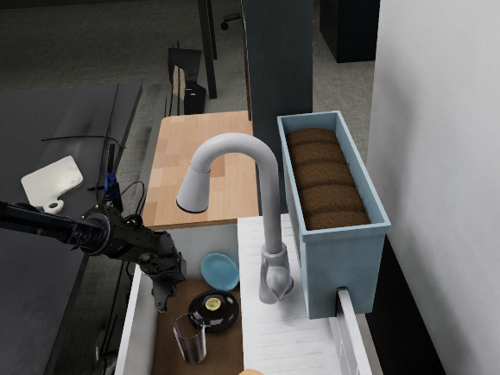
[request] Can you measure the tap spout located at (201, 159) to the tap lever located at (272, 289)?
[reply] Approximately 19.0 cm.
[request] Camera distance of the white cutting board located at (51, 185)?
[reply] Approximately 94.7 cm.
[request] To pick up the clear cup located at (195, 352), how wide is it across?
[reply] Approximately 4.0 cm.
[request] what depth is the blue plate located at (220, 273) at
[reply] Approximately 86.5 cm.
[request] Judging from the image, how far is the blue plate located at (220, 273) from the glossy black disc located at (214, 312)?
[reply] Approximately 8.0 cm.
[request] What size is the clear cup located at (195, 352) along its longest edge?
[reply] Approximately 7.7 cm.
